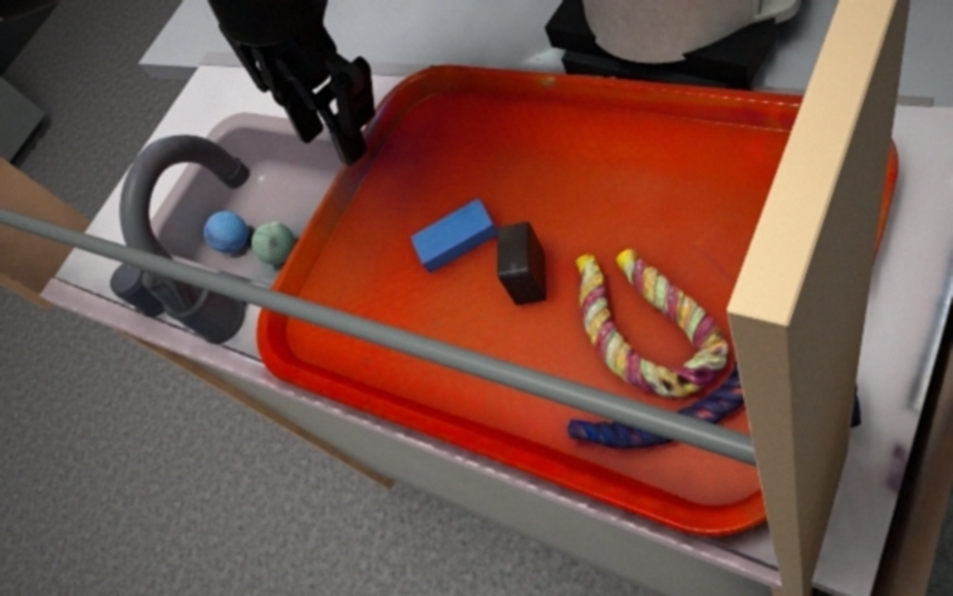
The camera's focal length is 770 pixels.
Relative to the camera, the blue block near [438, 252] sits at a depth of 56.8 cm.
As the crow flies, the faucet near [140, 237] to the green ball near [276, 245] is 17.0 cm.
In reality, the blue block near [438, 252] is 3.2 cm wide.
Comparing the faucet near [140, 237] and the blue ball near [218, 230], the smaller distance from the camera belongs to the faucet.
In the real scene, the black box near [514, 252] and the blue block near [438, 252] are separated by 7.9 cm, point to point.
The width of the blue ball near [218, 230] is 3.9 cm.
